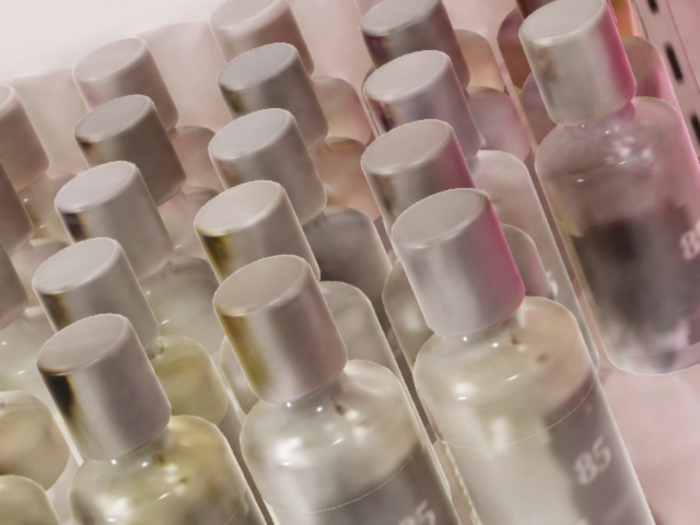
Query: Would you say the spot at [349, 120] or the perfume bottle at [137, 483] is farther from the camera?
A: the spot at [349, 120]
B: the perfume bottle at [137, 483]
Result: A
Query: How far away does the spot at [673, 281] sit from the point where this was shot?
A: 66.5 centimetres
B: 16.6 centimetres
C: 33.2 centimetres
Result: A
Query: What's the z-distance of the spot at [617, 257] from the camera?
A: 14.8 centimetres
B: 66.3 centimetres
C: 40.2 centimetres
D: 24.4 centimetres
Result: B
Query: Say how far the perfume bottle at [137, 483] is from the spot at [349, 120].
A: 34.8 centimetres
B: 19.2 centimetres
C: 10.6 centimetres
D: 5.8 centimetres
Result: B
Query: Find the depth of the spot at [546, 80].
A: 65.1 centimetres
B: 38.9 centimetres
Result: A
